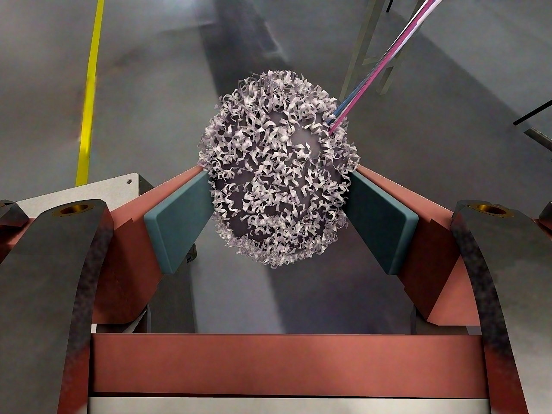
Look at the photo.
(1) How far away from the viewer does the scourer at (296,160) sit? A rough figure will do. Use a full sentence.
Solution: Seen from the camera, the scourer at (296,160) lies at a depth of 8 cm.
(2) Pixel (305,174) or pixel (40,208): which one is farther away from the camera? Use a full sentence.
Solution: Between pixel (305,174) and pixel (40,208), the greater distance from the camera belongs to pixel (40,208).
(3) What's nearer the camera in this picture, pixel (188,203) or pixel (308,231)? Use a full sentence.
Solution: When pixel (188,203) and pixel (308,231) are compared by distance to the camera, the closer is pixel (188,203).
(4) please estimate depth for pixel (318,189)
A rough figure will do. Use a full sentence.
Solution: By my estimate, pixel (318,189) is 8 cm from the camera.
(5) what is distance of pixel (286,208) to the camera
A rough figure will do. Tell me briefly.
Solution: The camera is separated from pixel (286,208) by 8 cm.
(6) distance the scourer at (296,160) and pixel (188,203)
A rough figure will do. Use a full sentence.
Solution: Pixel (188,203) lies at a distance from the scourer at (296,160) of about 4 cm.
